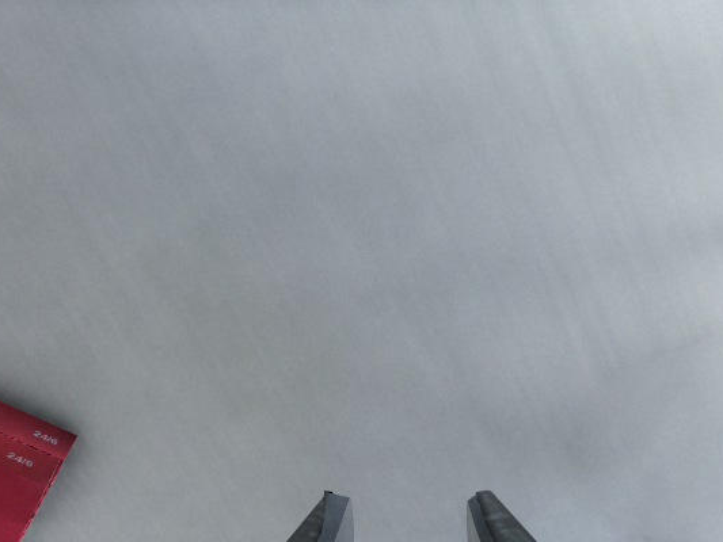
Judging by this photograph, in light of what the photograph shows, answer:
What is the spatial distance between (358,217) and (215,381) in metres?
0.08

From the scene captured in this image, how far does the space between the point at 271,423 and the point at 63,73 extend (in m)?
0.14

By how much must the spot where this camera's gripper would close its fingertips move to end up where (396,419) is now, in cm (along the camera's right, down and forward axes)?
(0.5, 1.4, 14.0)

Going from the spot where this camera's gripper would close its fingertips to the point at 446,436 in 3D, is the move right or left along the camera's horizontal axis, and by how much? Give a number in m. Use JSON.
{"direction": "right", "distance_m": 0.024}

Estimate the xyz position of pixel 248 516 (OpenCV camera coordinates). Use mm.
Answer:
(-42, 92, 287)

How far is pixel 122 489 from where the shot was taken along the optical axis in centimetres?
28.1

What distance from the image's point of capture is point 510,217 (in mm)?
262

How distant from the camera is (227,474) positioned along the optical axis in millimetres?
282

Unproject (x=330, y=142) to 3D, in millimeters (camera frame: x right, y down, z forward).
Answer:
(-10, -42, 252)

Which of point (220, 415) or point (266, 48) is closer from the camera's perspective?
point (266, 48)

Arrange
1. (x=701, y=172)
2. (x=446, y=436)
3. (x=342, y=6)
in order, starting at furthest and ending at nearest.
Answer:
(x=446, y=436) → (x=701, y=172) → (x=342, y=6)

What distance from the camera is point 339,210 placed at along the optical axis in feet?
0.85

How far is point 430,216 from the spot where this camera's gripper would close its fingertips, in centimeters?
13.5

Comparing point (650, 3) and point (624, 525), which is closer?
point (650, 3)

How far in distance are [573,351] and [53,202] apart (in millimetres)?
186

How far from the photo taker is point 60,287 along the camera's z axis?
10.21 inches

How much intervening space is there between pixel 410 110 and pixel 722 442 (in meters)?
0.17

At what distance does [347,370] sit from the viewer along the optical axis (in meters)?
0.27

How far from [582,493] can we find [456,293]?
0.316 ft

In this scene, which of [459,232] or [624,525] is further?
[624,525]

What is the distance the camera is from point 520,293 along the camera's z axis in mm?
269

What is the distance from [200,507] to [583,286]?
161 millimetres

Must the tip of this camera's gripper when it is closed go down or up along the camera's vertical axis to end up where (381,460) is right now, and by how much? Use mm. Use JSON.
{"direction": "down", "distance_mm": 30}

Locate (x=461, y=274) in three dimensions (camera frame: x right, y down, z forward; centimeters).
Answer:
(3.5, 0.1, 26.6)

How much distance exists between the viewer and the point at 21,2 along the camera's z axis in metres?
0.23

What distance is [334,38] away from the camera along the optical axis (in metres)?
0.24

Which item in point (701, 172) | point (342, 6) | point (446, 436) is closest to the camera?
point (342, 6)
